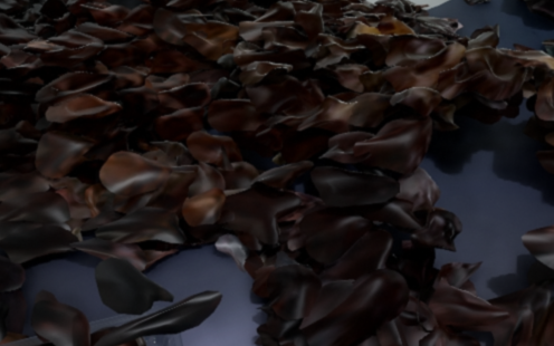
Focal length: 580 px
1. How much greater is the camera distance to the spot at (187,78) than to the spot at (73,191)?
4.8 inches
2. If I drew a straight line from the spot at (73,191) to the spot at (505,303), how long would it be?
17.5 inches
3. ok so the spot at (337,50) and the spot at (505,303), which one is further away from the camera in this shot
the spot at (337,50)
4. Quick one: depth of the spot at (223,300)?
21.7 inches
5. hey which is further back, the spot at (460,317) or the spot at (31,159)
the spot at (31,159)
